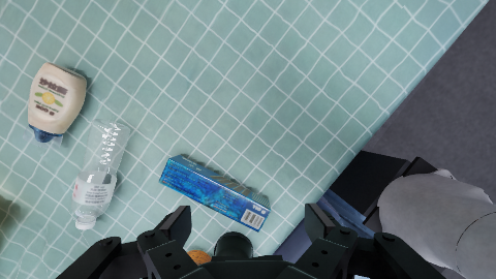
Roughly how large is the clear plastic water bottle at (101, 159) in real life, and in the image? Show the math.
Real span ≈ 20.2 cm
Endpoints: (85, 222), (112, 121)
Apparent span = √((112 − 85)² + (222 − 121)²) = 105 px
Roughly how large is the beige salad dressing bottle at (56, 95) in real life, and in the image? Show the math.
Real span ≈ 11.7 cm
Endpoints: (43, 130), (67, 69)
Apparent span = √((67 − 43)² + (130 − 69)²) = 66 px
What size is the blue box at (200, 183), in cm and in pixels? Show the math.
Real span ≈ 20.5 cm
Endpoints: (165, 166), (267, 217)
Apparent span = √((267 − 165)² + (217 − 166)²) = 114 px
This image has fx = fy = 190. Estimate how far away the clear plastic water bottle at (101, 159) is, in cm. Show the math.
Depth = focal length × real span / apparent span = 190 × 20.2 / 105 = 36.6 cm
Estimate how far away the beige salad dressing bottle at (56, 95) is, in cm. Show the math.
Depth = focal length × real span / apparent span = 190 × 11.7 / 66 = 33.7 cm
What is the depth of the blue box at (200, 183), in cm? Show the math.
Depth = focal length × real span / apparent span = 190 × 20.5 / 114 = 34.2 cm
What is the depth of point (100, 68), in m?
0.367
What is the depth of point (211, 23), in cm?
35.1
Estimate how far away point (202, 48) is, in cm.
35.8
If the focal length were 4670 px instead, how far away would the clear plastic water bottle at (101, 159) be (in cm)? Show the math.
Depth = focal length × real span / apparent span = 4670 × 20.2 / 105 = 898.4 cm
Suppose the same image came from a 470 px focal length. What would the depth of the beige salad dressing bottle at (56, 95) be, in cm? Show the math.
Depth = focal length × real span / apparent span = 470 × 11.7 / 66 = 83.3 cm
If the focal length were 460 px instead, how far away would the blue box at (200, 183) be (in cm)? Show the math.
Depth = focal length × real span / apparent span = 460 × 20.5 / 114 = 82.7 cm
